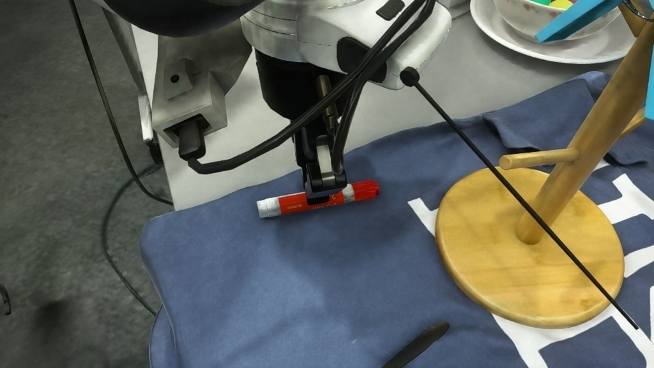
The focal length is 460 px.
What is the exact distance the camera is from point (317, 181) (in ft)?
1.087

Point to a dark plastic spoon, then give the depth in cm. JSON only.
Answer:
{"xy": [407, 357], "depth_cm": 35.2}

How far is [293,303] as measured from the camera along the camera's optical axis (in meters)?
0.392

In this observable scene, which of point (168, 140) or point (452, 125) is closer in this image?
point (452, 125)

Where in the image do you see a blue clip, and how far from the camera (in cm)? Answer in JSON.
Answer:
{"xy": [553, 33], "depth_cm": 24.5}

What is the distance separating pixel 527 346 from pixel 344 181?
19.7cm

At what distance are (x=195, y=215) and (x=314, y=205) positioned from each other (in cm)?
11.9

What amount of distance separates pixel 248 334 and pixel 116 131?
0.808 m

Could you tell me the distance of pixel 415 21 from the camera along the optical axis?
0.777 ft

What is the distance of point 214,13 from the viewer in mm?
176

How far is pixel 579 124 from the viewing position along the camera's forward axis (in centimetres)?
49.0

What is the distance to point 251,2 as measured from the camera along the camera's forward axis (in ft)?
0.597

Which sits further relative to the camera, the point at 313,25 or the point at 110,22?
the point at 110,22

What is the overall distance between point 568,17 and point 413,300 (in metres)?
0.247

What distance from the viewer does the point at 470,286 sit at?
383 mm

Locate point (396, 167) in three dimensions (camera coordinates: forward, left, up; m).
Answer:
(0.485, -0.074, 0.017)

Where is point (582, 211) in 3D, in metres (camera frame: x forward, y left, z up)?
(0.427, -0.239, -0.026)

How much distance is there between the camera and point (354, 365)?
14.15 inches
